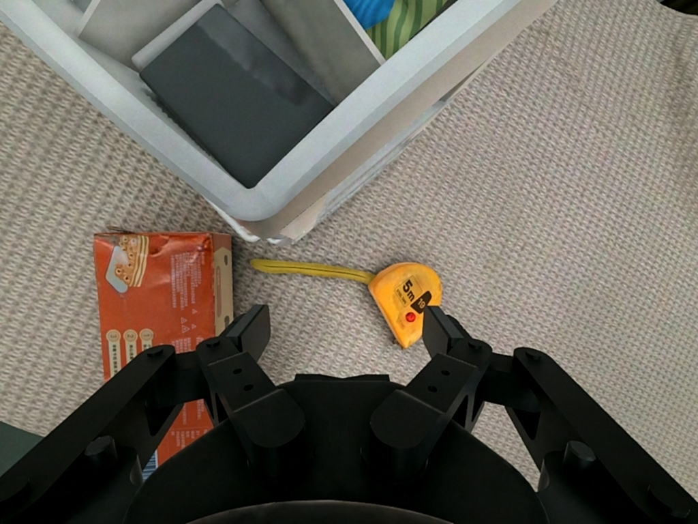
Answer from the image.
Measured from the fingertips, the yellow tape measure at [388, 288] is 4 inches away.
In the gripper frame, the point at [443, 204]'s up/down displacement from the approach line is 2 inches up.
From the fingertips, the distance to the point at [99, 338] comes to 10 inches.
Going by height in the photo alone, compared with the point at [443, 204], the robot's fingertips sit lower.
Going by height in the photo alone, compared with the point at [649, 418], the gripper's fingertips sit higher.
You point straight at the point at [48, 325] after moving 11 inches to the left and 2 inches down.
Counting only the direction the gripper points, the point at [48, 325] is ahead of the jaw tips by 3 inches.
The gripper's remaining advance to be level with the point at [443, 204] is 6 inches.
